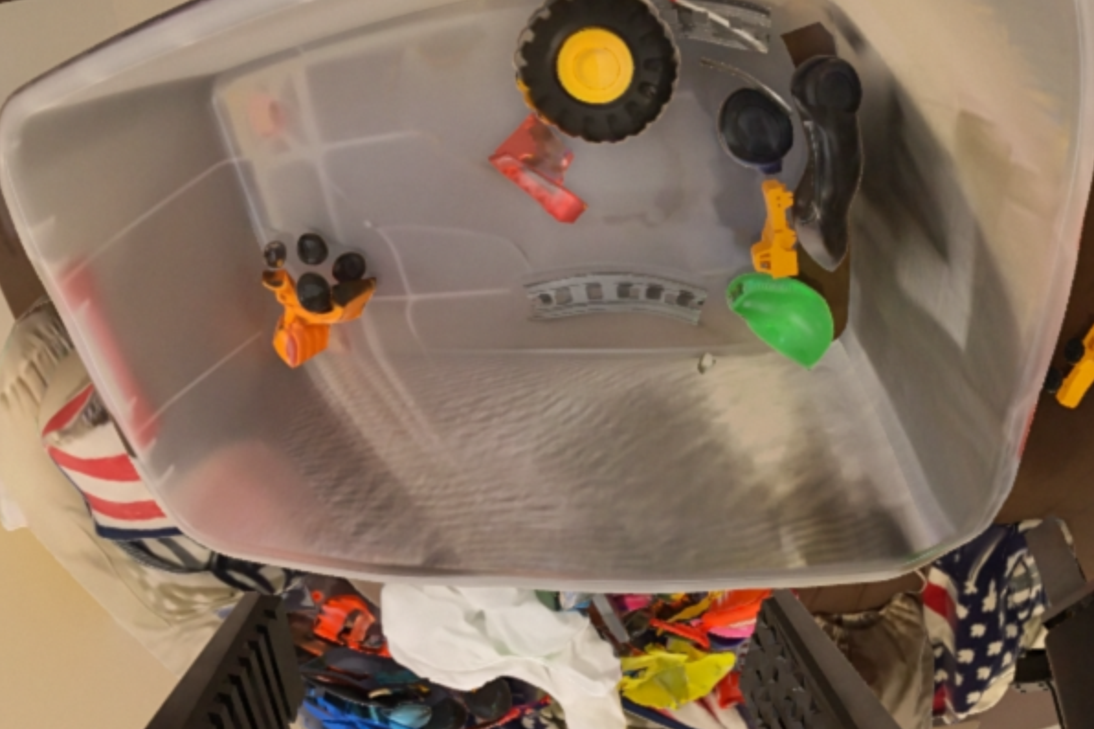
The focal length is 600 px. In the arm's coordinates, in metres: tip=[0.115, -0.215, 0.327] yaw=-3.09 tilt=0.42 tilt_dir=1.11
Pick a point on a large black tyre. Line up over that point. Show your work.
Large black tyre: at (580, 37)
Going straight down, the gripper lands at: (617, 160)
Error right in the image ≈ -0.020 m
Error up in the image ≈ 0.073 m
Image right, in the arm's axes = (cos(yaw), sin(yaw)) = (cos(-3.09), sin(-3.09)) = (-0.999, -0.052)
Image up, in the arm's axes = (-sin(yaw), cos(yaw)) = (0.052, -0.999)
Move = error right * image right + error up * image up = -0.020 * (-0.999, -0.052) + 0.073 * (0.052, -0.999) = (0.024, -0.072) m
Goal = tip + move = (0.115, -0.215) + (0.024, -0.072) = (0.139, -0.287) m
Length of the move = sqrt(0.024^2 + (-0.072)^2) = 0.076 m
Already lined up (within 0.02 m)? 0.076 >= 0.02, so no
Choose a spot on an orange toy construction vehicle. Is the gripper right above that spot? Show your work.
Orange toy construction vehicle: at (301, 305)
Going straight down, the gripper lands at: (617, 160)
Error right in the image ≈ -0.186 m
Error up in the image ≈ -0.089 m
Image right, in the arm's axes = (cos(yaw), sin(yaw)) = (cos(-3.09), sin(-3.09)) = (-0.999, -0.052)
Image up, in the arm's axes = (-sin(yaw), cos(yaw)) = (0.052, -0.999)
Move = error right * image right + error up * image up = -0.186 * (-0.999, -0.052) + (-0.089) * (0.052, -0.999) = (0.181, 0.099) m
Goal = tip + move = (0.115, -0.215) + (0.181, 0.099) = (0.296, -0.116) m
Length of the move = sqrt(0.181^2 + 0.099^2) = 0.206 m
Lined up (within 0.02 m)? 0.206 >= 0.02, so no
